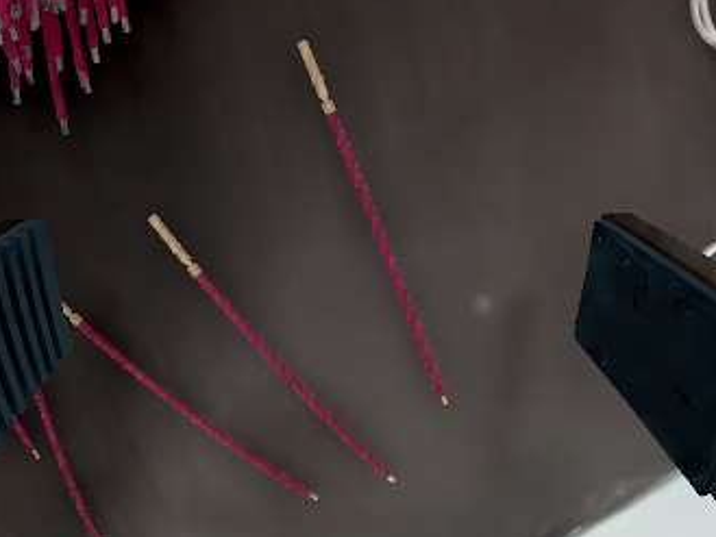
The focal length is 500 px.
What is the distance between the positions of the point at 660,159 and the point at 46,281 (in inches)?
5.56

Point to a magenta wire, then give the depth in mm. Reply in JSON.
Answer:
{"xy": [303, 48], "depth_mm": 92}

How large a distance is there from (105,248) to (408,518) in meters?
0.111

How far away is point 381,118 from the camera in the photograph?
101 millimetres

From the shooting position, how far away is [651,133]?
4.40 inches

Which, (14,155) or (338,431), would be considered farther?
(338,431)

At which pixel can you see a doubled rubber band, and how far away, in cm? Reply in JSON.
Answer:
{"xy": [712, 40], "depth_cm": 10.4}

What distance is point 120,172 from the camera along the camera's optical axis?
9.7 cm

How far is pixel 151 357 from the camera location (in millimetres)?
110

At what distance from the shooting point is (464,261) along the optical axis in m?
0.114

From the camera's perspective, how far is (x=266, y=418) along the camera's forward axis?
0.119 meters

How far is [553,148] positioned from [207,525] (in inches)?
5.37

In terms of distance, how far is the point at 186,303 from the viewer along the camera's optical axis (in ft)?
0.353

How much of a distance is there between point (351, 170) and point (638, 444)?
13.2cm

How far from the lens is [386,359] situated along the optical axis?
4.66 inches

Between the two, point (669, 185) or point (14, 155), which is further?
point (669, 185)

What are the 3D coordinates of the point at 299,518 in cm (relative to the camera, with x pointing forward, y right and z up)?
(13.1, -1.6, -7.2)

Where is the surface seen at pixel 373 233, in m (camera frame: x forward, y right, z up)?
(0.109, 0.003, 0.008)

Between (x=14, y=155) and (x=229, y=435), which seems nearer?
(x=14, y=155)
